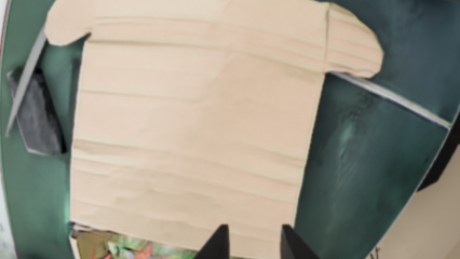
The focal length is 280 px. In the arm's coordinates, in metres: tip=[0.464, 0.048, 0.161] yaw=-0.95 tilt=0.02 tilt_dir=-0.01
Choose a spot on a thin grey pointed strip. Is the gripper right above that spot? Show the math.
Thin grey pointed strip: at (34, 52)
Spot straight below the gripper: (252, 159)
Gap right in the picture: about -0.169 m
Gap up in the picture: about 0.074 m
Picture right, in the arm's axes = (cos(yaw), sin(yaw)) = (cos(-0.95), sin(-0.95)) = (0.582, -0.813)
Picture up, in the arm's axes = (-sin(yaw), cos(yaw)) = (0.813, 0.582)
Move = gap right * picture right + gap up * picture up = -0.169 * (0.582, -0.813) + 0.074 * (0.813, 0.582) = (-0.038, 0.180) m
Goal = tip + move = (0.464, 0.048) + (-0.038, 0.180) = (0.426, 0.228) m
Length of the move = sqrt((-0.038)^2 + 0.180^2) = 0.184 m
Lined up (within 0.02 m)? 0.184 >= 0.02, so no
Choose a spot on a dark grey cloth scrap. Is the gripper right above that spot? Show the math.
Dark grey cloth scrap: at (48, 136)
Spot straight below the gripper: (252, 159)
Gap right in the picture: about -0.171 m
Gap up in the picture: about 0.003 m
Picture right, in the arm's axes = (cos(yaw), sin(yaw)) = (cos(-0.95), sin(-0.95)) = (0.582, -0.813)
Picture up, in the arm's axes = (-sin(yaw), cos(yaw)) = (0.813, 0.582)
Move = gap right * picture right + gap up * picture up = -0.171 * (0.582, -0.813) + 0.003 * (0.813, 0.582) = (-0.097, 0.141) m
Goal = tip + move = (0.464, 0.048) + (-0.097, 0.141) = (0.367, 0.189) m
Length of the move = sqrt((-0.097)^2 + 0.141^2) = 0.171 m
Lined up (within 0.02 m)? 0.171 >= 0.02, so no
